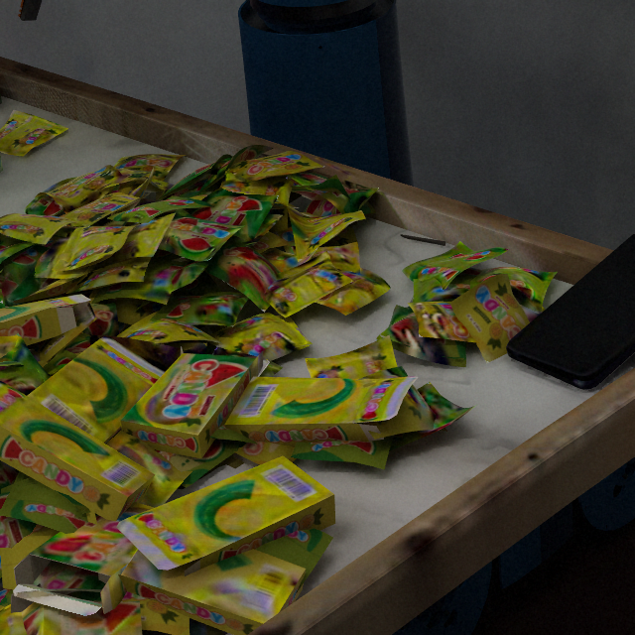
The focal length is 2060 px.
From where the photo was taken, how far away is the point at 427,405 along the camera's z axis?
1.34m

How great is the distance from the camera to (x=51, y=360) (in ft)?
4.59

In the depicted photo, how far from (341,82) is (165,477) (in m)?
0.82

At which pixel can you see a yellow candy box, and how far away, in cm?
[329, 419], 131.2 cm

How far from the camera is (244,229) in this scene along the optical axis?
1.55 metres

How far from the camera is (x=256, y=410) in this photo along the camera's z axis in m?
1.35

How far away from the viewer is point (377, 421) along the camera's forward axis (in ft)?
4.30

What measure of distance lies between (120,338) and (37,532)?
0.22 meters

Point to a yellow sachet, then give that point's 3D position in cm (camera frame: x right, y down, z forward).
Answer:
[37,133], at (-24.8, -16.3, 182.4)

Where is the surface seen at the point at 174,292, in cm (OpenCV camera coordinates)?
(-10.5, -1.9, 151.3)

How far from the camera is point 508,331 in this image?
1.44 meters

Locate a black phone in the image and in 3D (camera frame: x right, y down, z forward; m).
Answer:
[597,342], at (0.190, 0.017, 1.400)

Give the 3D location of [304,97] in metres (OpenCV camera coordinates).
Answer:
(-0.013, -0.220, 2.061)

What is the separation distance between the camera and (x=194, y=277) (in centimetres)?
147.9

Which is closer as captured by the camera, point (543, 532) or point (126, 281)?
point (126, 281)

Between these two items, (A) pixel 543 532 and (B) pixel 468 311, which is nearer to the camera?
(B) pixel 468 311

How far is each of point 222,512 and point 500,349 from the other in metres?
0.29

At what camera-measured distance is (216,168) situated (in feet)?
5.41

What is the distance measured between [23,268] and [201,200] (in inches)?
5.99
